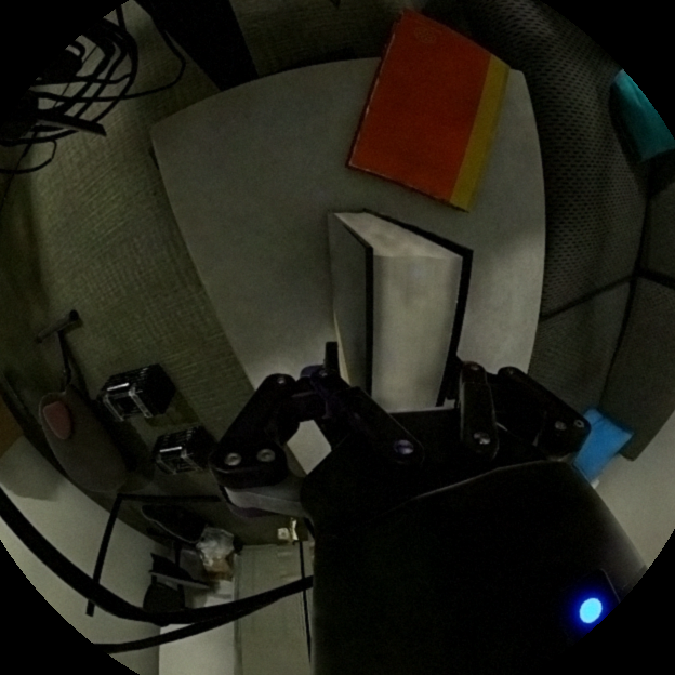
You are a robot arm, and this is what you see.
What depth would a depth sensor at the camera report for pixel (x=209, y=307)? Roughly is fine.
Answer: 80 cm.
By how much does the camera's distance to pixel (x=140, y=201) exceed its distance to the book @ (x=397, y=336)? Roughly is fine.
Answer: 47 cm.
camera to pixel (x=603, y=447) distance pls
Roughly is fine.
Answer: 65 cm.
Checking: how far is pixel (x=637, y=326) from my camera right now? Roughly is fine.
Answer: 51 cm.
Compute the norm of the vector from the book @ (x=397, y=336) to pixel (x=637, y=326). Roughly is fine.
Answer: 107 cm.
How far back from the lens is pixel (x=379, y=183)? Roughly is fine.
Answer: 29 cm.
Looking at this photo, what's the depth of pixel (x=609, y=383)? Roughly is fine.
Answer: 69 cm.
distance from pixel (x=609, y=383) to pixel (x=209, y=307)? Roughly is fine.
Answer: 155 cm.
